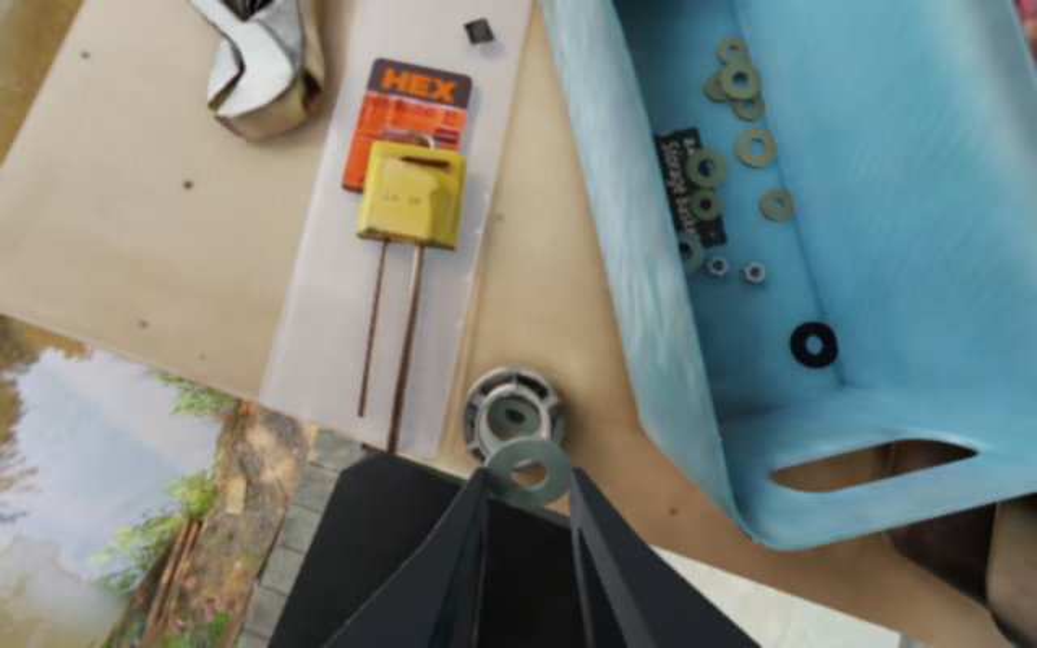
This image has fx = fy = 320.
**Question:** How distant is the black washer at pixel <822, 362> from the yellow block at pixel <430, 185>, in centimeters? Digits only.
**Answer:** 21.8

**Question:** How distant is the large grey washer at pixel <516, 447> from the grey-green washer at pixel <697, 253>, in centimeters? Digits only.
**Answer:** 14.4

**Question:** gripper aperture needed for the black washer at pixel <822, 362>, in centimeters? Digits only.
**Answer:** 2.5

